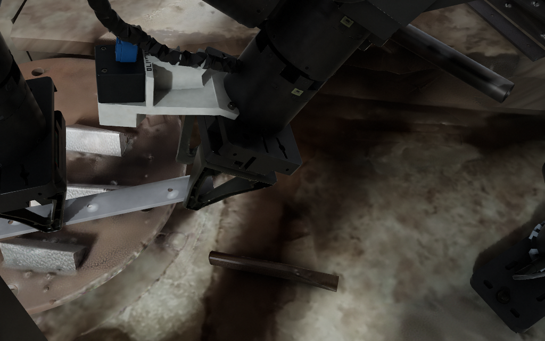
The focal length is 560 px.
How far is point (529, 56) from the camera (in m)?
0.626
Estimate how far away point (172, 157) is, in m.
0.581
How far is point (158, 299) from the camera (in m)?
0.571
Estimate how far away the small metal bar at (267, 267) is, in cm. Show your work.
Real span ≈ 13.7 cm
Edges: (208, 255), (337, 283)
Span in pixels = √((337 - 208)² + (283 - 255)²) = 132 px
Depth = focal length × real span / span in pixels = 560 × 13.7 / 132 = 58.1 cm
